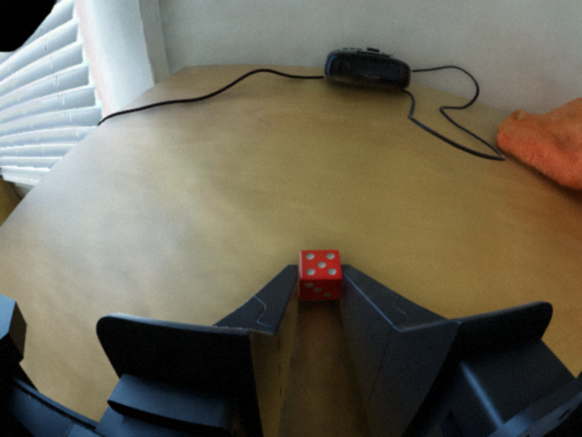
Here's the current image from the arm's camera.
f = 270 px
Which one is closer up, the black cable at (418, 124) or the point at (367, 66)?
A) the point at (367, 66)
B) the black cable at (418, 124)

B

How far would I have to move to get from the point at (344, 5) to the red die at (324, 281) in a straight line?
A) 37.5 centimeters
B) 21.5 centimeters
C) 12.4 centimeters
D) 65.2 centimeters

A

How far is the red die at (324, 281) from where the picture was taken?
A) 15.5 centimeters
B) 9.4 centimeters

B

Find out if the point at (344, 5) is farther than 10 centimeters from the camera
A) No
B) Yes

B

nearer the camera? the point at (213, 61) or the point at (366, 71)
A) the point at (213, 61)
B) the point at (366, 71)

B

